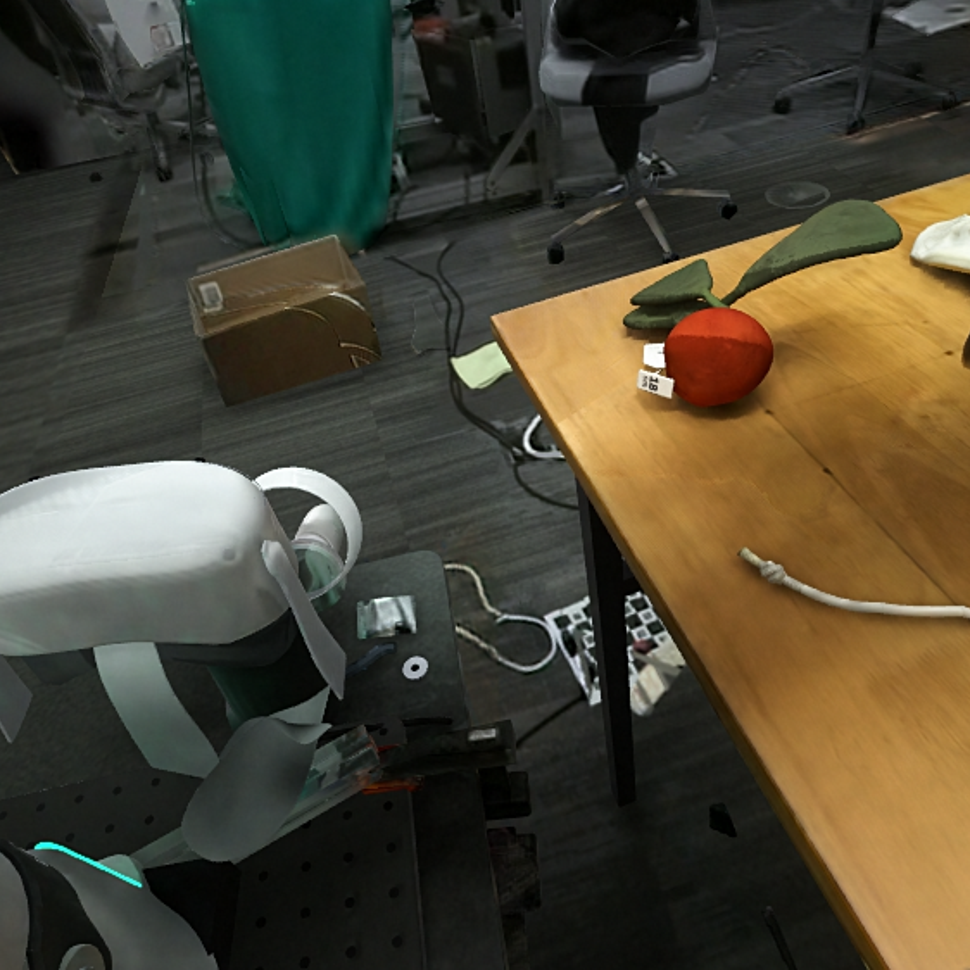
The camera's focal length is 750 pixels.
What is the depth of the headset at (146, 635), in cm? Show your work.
Physical span ≈ 22.3 cm
Edge pixels: (55, 474), (263, 842)
Apparent span = √((263 - 55)² + (842 - 474)²) = 423 px
Distance = focal length · physical span / apparent span = 750 · 22.3 / 423 = 39.5 cm
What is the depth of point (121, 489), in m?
0.397
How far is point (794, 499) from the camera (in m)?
0.479
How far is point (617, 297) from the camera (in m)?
0.676
